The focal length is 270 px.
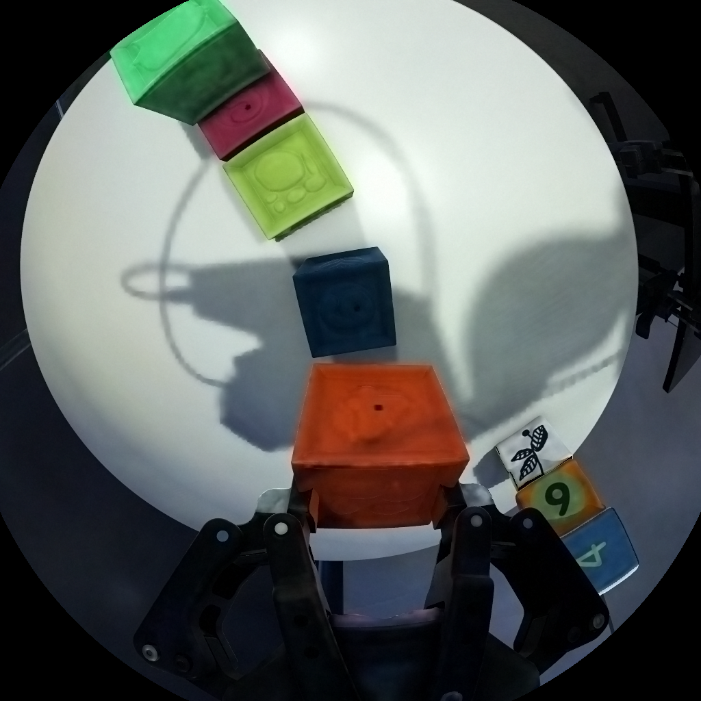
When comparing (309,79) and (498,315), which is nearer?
(309,79)

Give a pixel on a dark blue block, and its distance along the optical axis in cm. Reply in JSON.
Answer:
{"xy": [339, 315], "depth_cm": 15.7}

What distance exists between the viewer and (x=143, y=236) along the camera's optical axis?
170 mm

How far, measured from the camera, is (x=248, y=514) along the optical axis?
398 millimetres

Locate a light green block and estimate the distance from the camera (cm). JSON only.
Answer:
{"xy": [302, 173], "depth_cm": 11.7}

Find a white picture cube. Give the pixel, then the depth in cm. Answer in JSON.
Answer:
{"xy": [543, 441], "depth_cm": 24.9}

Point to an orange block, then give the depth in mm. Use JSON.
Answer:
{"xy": [356, 423], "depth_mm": 88}

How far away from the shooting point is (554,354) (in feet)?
0.77

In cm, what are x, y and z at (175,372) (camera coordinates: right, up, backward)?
(-18.6, -2.4, -24.1)

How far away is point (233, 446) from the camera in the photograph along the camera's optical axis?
296 millimetres

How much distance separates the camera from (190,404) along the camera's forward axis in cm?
26.2

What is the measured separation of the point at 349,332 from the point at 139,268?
20.6 cm

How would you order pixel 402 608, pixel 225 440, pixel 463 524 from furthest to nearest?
1. pixel 402 608
2. pixel 225 440
3. pixel 463 524

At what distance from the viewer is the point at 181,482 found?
14.04 inches

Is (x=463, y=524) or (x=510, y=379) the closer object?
(x=463, y=524)

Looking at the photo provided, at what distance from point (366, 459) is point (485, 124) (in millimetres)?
233

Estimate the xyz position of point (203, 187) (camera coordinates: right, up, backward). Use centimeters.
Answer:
(-11.3, 12.5, -15.6)

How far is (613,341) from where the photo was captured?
8.86 inches

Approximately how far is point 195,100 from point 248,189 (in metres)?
0.06

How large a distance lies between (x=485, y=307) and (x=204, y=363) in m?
0.27

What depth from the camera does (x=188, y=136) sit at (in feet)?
0.43
